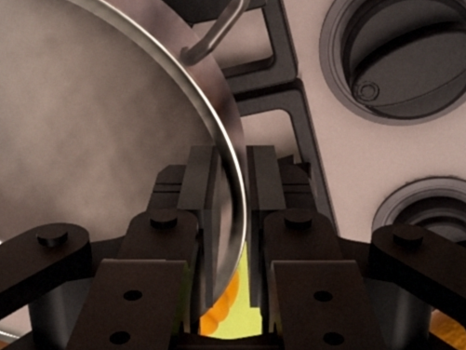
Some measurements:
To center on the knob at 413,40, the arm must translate right.
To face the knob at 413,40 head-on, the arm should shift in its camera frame up.
